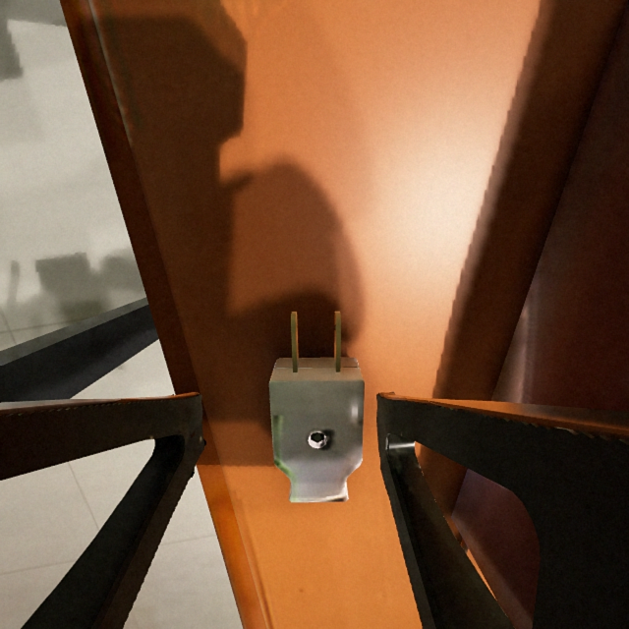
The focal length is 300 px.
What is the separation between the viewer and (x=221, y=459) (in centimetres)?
10.9

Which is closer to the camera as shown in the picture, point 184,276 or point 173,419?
point 173,419

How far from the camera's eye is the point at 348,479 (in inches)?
4.39

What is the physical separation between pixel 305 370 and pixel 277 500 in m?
0.062

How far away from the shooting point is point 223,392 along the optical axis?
102 millimetres

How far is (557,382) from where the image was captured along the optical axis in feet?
0.256

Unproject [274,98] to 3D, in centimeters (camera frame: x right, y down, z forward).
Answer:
(-1.1, -5.8, 7.9)

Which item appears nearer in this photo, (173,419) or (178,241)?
(173,419)

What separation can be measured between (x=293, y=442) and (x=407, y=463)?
0.110 ft

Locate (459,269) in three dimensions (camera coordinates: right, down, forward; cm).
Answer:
(4.4, -1.4, 9.1)

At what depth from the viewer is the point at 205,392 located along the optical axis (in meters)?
0.102

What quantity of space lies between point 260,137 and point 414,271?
59 millimetres

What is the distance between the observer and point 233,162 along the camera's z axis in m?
0.083

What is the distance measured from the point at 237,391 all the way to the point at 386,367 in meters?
0.052

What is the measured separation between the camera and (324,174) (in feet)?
0.274

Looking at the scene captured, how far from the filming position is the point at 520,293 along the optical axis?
9.2cm
